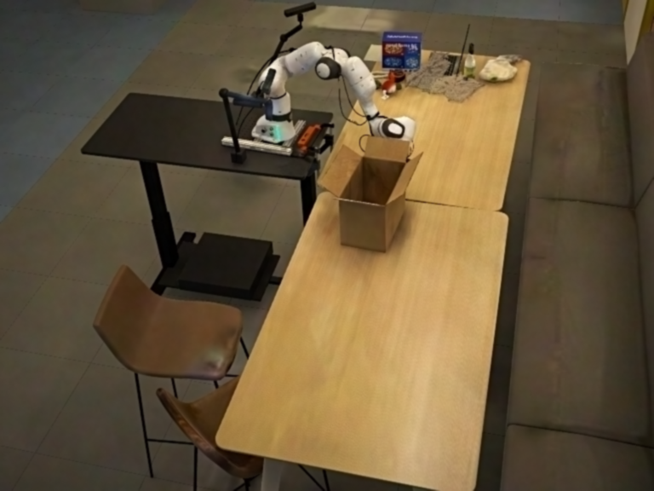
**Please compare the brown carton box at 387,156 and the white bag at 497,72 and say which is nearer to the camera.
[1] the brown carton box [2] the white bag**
1

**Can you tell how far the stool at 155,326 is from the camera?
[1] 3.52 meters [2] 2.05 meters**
1

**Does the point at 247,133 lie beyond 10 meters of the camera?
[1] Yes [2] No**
2

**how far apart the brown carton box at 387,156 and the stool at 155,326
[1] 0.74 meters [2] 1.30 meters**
2

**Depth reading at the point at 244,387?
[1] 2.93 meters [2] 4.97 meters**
1

